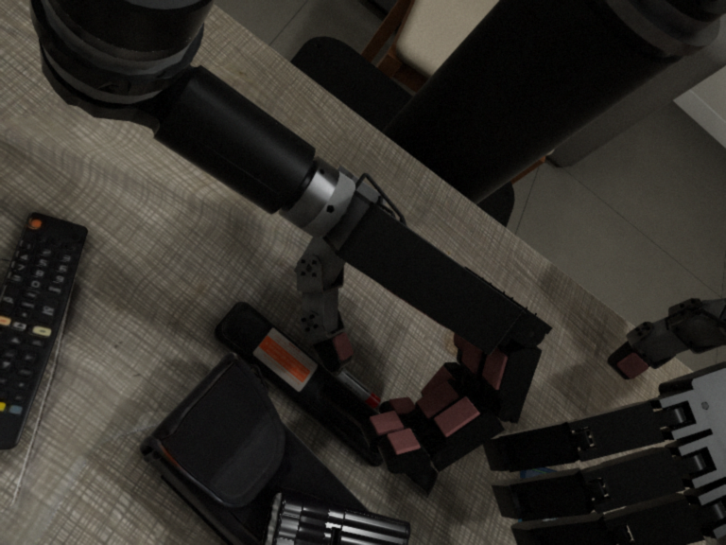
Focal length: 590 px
**Question:** Tell me: point (27, 43) or point (409, 528), which is nearer the camera?
a. point (409, 528)
b. point (27, 43)
**Answer:** a

**Question:** What is the distance between the camera and the black case at pixel (224, 427)?
a. 5.9 inches
b. 3.6 inches
c. 9.7 inches
d. 15.9 inches
**Answer:** d

**Question:** What's the 3D distance point (297, 530) to the black case at pixel (224, 427)?
a. 4.9 inches
b. 2.2 inches
c. 3.3 inches
d. 7.2 inches
**Answer:** c

**Question:** As seen in the photo, which lies farther from the camera: point (646, 40) or point (297, 530)?
a. point (297, 530)
b. point (646, 40)
**Answer:** b

**Question:** Which is nearer to the camera, would you say: point (240, 117) or point (593, 482)?
a. point (593, 482)
b. point (240, 117)
**Answer:** b

